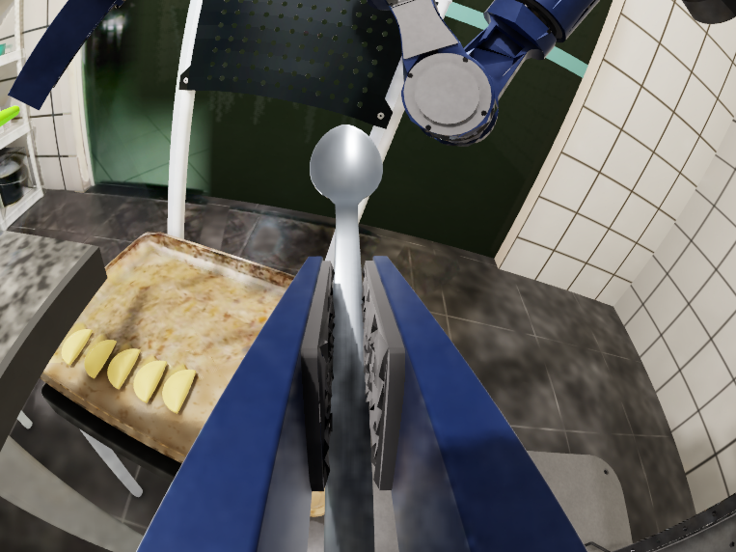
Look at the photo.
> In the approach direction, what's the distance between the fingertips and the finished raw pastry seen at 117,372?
Estimated 22.4 centimetres.
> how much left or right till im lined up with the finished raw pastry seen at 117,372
Roughly 26.1 centimetres to the left.
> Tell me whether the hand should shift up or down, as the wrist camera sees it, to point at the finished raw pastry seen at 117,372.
Down from the camera's view.
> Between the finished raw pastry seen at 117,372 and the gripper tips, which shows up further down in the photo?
In the photo, the finished raw pastry seen at 117,372 appears further down.
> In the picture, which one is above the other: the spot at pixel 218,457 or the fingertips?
In the picture, the fingertips are above the spot at pixel 218,457.
